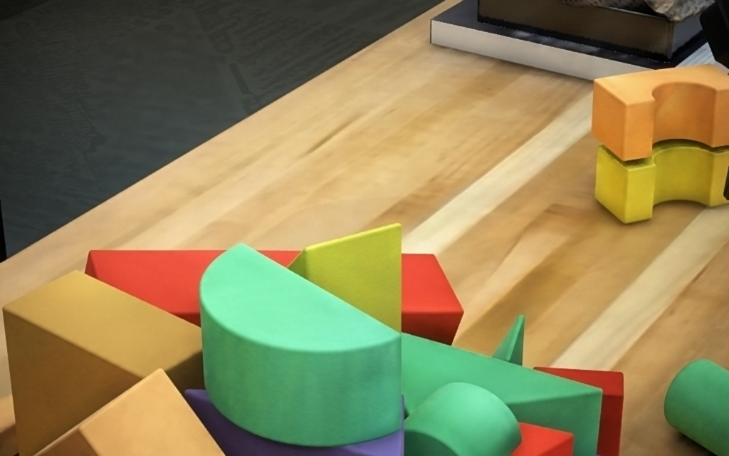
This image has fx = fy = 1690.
What depth would a depth sensor at the camera report for the green block at <284, 327>? Report lengths in millimetres. Answer in a sentence.
The z-distance from the camera to the green block at <284, 327> is 518 mm.
Estimate the camera's range to the orange block at <633, 127>. Report lengths in millimetres. Answer in a sentence.
The depth of the orange block at <633, 127> is 949 mm.
open gripper how much for the green block at <284, 327>? Report lengths in millimetres. Answer in a sentence.
The physical width of the green block at <284, 327> comes out to 50 mm.
How much length does the green block at <284, 327> have? Report lengths in millimetres. Answer in a sentence.
A ruler laid along the green block at <284, 327> would read about 72 mm.
